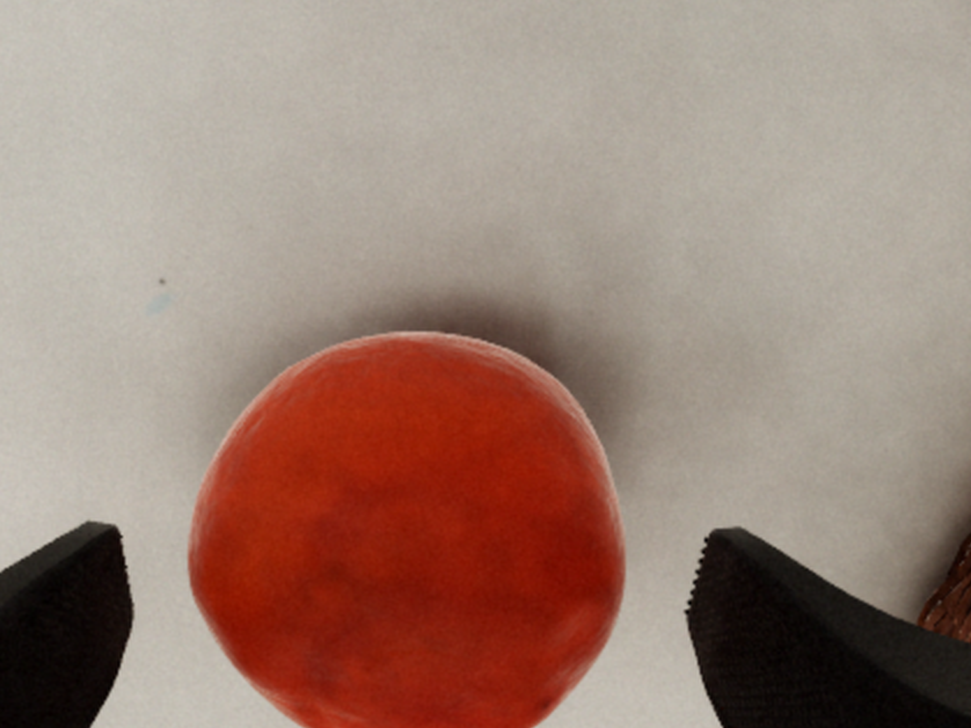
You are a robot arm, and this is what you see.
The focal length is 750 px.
Q1. Is the spot at 858,33 within a radius of 0.2 m around the gripper fingertips? Answer in JSON.
A1. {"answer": true}

